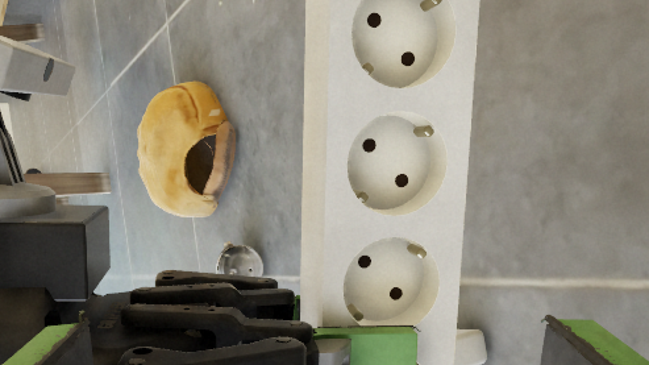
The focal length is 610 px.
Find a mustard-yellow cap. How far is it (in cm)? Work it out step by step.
Location: (182, 113)
Edge pixels: (186, 83), (186, 217)
Span in the image = 217 − 83 = 134 px
Physical span ≈ 18.7 cm
Distance = focal length × physical span / span in the image = 610 × 18.7 / 134 = 85.1 cm
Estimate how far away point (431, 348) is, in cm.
22.8
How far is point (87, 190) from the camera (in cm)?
134.6
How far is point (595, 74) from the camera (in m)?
0.37
